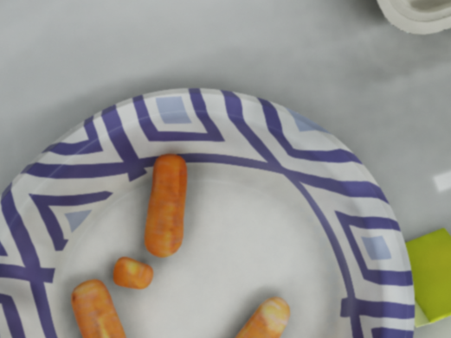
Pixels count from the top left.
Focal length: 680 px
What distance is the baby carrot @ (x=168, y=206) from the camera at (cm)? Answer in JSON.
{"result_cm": 24.9}
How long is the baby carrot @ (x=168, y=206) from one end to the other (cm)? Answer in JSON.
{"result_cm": 3.9}
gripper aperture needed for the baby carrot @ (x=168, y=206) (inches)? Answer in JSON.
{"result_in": 0.5}
